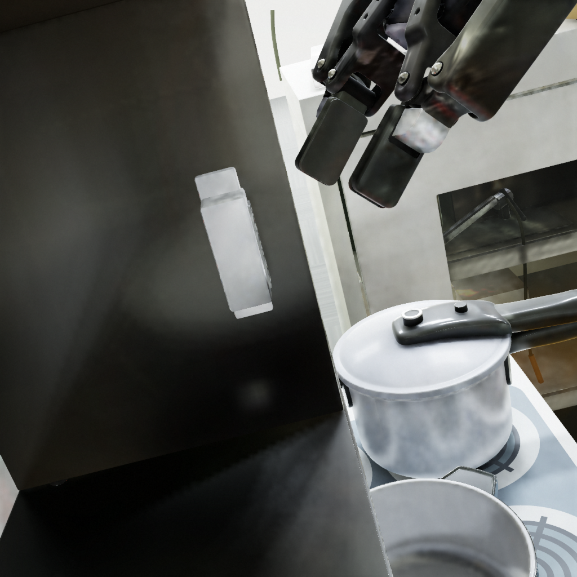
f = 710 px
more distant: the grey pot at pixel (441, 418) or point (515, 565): grey pot at pixel (441, 418)
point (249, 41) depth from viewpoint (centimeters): 20.7
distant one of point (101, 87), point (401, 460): point (401, 460)
